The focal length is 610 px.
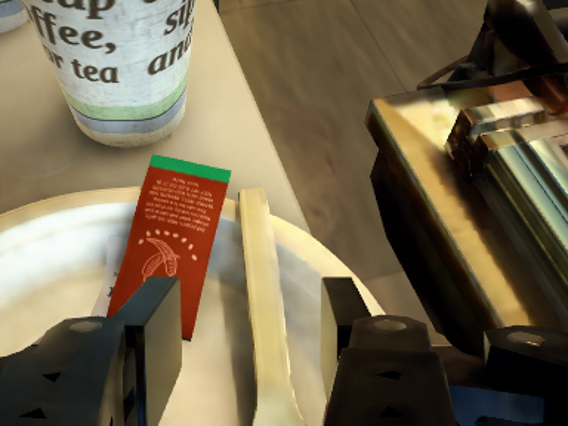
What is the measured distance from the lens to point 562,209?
355mm

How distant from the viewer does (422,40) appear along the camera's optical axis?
5.696 ft

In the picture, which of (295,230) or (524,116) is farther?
(524,116)

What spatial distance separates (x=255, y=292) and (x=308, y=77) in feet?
4.655

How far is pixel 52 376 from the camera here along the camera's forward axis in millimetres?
64

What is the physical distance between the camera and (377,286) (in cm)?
127.0

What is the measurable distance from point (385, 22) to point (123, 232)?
1.638 m

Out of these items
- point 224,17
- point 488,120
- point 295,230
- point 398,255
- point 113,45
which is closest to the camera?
point 113,45

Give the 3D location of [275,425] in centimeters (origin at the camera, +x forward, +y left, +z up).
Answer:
(22.7, 0.3, -7.9)

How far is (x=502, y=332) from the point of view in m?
0.091

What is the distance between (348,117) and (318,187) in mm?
239

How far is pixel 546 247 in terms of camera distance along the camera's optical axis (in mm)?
352

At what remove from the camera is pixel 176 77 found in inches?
11.41

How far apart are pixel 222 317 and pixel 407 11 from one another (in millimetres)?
1718

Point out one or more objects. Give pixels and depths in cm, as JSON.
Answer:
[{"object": "spoon", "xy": [262, 287], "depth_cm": 24.9}]

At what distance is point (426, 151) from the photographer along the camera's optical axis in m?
0.424

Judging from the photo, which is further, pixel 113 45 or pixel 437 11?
pixel 437 11

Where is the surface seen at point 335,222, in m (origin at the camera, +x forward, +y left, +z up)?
(1.352, -0.112, -0.021)
